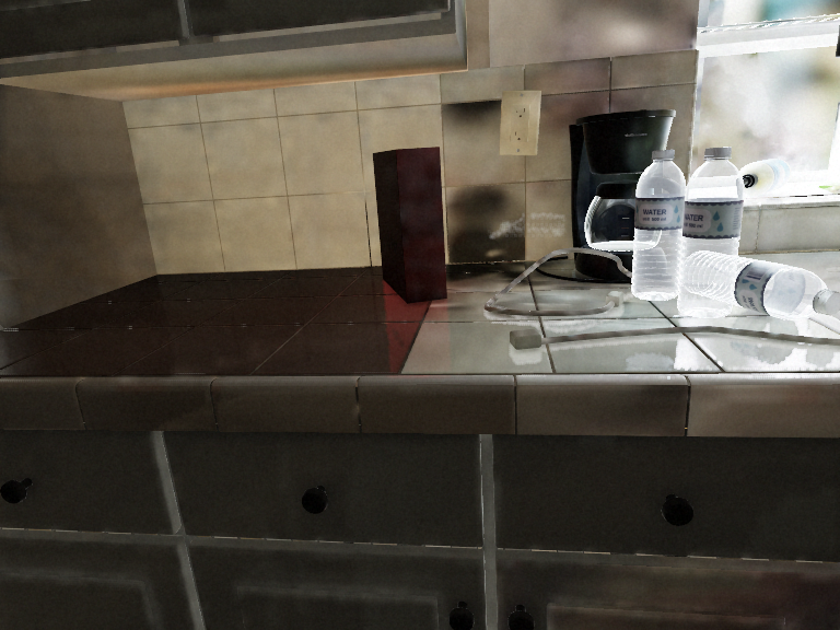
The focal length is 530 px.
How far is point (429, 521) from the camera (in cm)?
57.2
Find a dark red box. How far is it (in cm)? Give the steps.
Position in the image: (396, 170)
Opposite edges: (406, 148), (415, 302)
Apparent size = sqrt((415 - 406)^2 + (302 - 148)^2) = 154 px
Actual size ≈ 22.1 cm
Distance = focal length * actual size / apparent size = 530 * 22.1 / 154 = 76.1 cm
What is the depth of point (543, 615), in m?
0.588
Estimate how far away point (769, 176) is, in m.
1.061
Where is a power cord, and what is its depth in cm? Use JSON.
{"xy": [531, 341], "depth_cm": 58.0}
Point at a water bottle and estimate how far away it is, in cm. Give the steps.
Position in the image: (700, 275)
Opposite edges: (705, 318), (717, 157)
Apparent size = sqrt((717 - 705)^2 + (318 - 157)^2) = 161 px
Actual size ≈ 18.6 cm
Distance = focal length * actual size / apparent size = 530 * 18.6 / 161 = 61.2 cm
